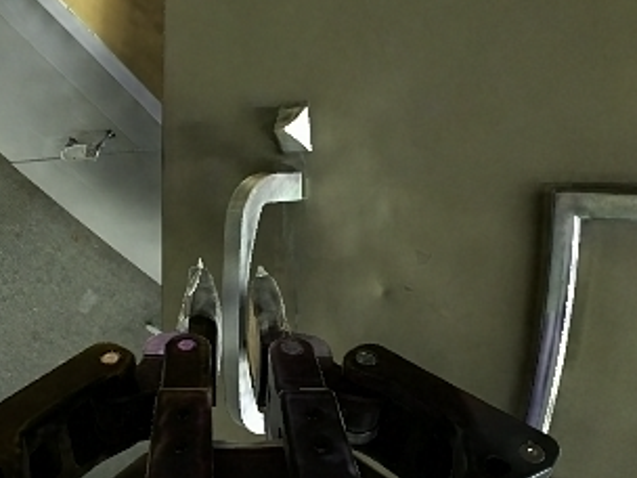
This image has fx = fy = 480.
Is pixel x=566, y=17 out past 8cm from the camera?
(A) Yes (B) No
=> (A)
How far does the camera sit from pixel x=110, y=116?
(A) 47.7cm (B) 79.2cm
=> (A)
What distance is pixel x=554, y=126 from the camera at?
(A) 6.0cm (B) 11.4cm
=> (B)
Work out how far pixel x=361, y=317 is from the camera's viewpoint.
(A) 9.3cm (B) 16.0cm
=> (B)
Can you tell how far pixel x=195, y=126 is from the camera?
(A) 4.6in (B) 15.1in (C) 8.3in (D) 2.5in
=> (C)
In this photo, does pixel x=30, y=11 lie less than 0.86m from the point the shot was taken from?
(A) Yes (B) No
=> (A)
